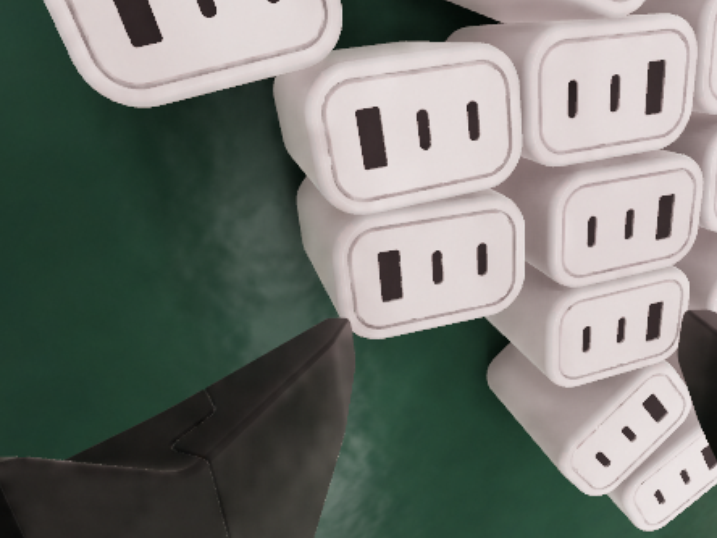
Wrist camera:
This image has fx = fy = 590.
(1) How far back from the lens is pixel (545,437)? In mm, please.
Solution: 167 mm or so.
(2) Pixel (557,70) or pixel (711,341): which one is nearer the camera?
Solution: Pixel (711,341) is closer.
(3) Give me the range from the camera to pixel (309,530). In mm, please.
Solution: That's 88 mm.
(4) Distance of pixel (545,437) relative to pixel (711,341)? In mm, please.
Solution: Roughly 89 mm in a straight line.
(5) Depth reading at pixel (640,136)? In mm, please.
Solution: Its depth is about 130 mm.
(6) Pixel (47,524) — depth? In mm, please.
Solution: Maybe 43 mm.
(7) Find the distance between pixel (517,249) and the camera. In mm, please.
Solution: I'd say 132 mm.
